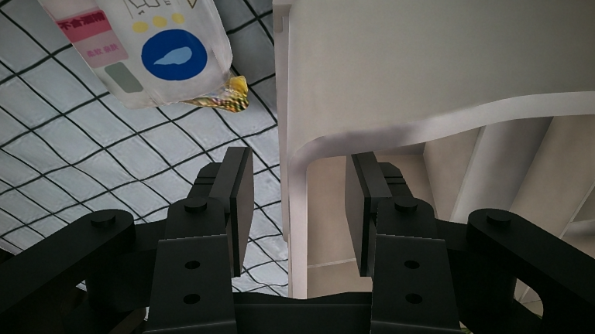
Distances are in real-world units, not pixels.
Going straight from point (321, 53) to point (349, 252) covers 7.0 centimeters.
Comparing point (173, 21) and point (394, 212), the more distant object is point (173, 21).
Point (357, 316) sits 8.2 centimeters from the camera.
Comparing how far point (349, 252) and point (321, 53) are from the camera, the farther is point (349, 252).
